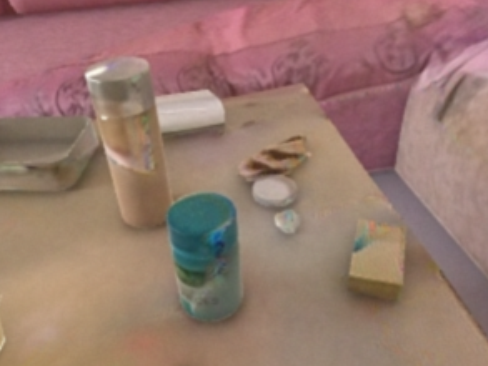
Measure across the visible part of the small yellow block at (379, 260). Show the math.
Physical span ≈ 4.9 cm
Edges: (353, 256), (402, 264)
Span in the image = sqrt((402 - 353)^2 + (264 - 256)^2) = 50 px
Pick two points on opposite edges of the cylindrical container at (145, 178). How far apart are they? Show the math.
Physical span ≈ 6.4 cm
Edges: (111, 171), (166, 161)
Span in the image = sqrt((166 - 111)^2 + (171 - 161)^2) = 56 px
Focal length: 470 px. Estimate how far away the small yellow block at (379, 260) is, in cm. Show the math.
Distance = focal length * physical span / span in the image = 470 * 4.9 / 50 = 46.1 cm
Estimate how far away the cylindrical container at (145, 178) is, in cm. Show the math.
Distance = focal length * physical span / span in the image = 470 * 6.4 / 56 = 53.7 cm
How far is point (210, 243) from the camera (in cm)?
39.7
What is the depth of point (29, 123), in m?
0.74
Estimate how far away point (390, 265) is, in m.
0.47
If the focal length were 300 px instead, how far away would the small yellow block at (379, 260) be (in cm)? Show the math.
Distance = focal length * physical span / span in the image = 300 * 4.9 / 50 = 29.4 cm
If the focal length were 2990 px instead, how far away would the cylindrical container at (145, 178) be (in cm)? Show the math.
Distance = focal length * physical span / span in the image = 2990 * 6.4 / 56 = 341.7 cm
